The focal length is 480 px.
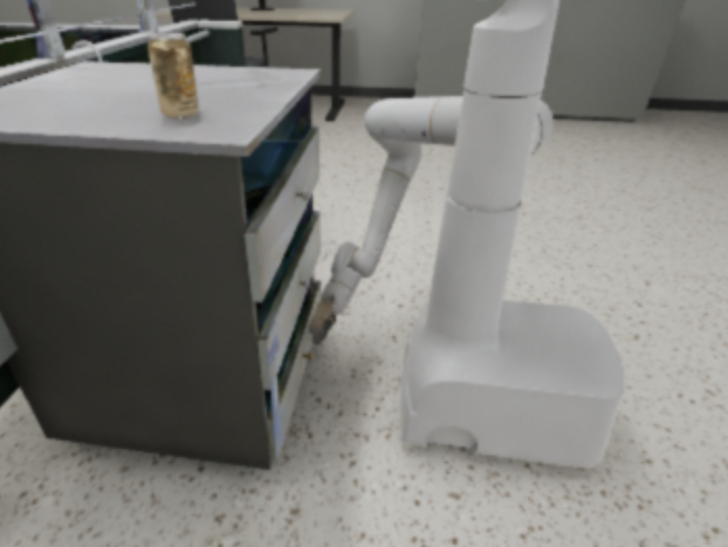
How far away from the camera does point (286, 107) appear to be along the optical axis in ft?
2.968

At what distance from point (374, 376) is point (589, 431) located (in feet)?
1.973

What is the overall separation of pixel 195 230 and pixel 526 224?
198.1cm

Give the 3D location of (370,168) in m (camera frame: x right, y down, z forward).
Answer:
(0.025, -0.650, 3.031)

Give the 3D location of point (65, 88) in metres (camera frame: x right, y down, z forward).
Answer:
(-0.626, -0.383, 0.970)

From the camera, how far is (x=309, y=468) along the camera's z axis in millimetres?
1187

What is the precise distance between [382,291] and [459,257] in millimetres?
843

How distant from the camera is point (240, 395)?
979 mm

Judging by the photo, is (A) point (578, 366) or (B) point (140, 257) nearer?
(B) point (140, 257)

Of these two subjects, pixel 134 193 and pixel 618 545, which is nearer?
pixel 134 193

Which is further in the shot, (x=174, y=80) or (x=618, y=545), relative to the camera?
(x=618, y=545)

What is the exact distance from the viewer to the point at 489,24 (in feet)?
2.813

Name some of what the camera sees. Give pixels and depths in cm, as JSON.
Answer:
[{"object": "drawer", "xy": [297, 159], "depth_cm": 105.6}, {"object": "gold can", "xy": [180, 69], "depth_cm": 75.6}]

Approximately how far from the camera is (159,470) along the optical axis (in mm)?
1151

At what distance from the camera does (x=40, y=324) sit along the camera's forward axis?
0.928 m

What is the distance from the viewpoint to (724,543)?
1.101 meters

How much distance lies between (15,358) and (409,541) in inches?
37.98

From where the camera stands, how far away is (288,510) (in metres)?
1.088
